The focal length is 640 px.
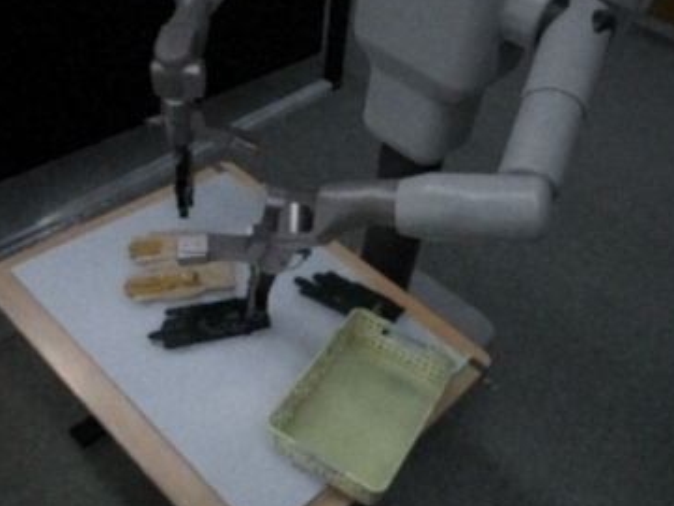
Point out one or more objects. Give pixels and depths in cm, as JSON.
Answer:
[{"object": "beige glove", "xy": [144, 292], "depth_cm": 119.2}, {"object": "green plastic basket", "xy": [335, 437], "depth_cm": 102.7}]

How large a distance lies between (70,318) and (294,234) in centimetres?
51.2

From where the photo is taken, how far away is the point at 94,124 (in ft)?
7.052

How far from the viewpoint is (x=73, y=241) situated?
50.61 inches

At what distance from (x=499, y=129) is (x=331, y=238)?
2.220 m

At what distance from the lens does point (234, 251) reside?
3.152 ft

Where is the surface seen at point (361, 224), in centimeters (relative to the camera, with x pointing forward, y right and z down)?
(87.0, 3.4, -3.7)

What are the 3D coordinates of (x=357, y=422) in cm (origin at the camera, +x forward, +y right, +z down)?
(105.1, 3.5, 28.3)

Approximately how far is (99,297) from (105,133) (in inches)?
46.00

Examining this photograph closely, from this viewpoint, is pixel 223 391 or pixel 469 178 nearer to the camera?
pixel 469 178

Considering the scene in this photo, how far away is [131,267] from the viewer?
1.251m

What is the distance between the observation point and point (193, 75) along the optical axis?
1102mm

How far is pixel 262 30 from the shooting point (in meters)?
2.471

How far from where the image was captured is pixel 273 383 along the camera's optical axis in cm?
109.3

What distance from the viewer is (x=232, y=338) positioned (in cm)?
115.3

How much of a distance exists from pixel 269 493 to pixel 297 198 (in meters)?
0.443

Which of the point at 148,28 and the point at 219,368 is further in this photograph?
the point at 148,28

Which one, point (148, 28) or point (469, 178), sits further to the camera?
point (148, 28)
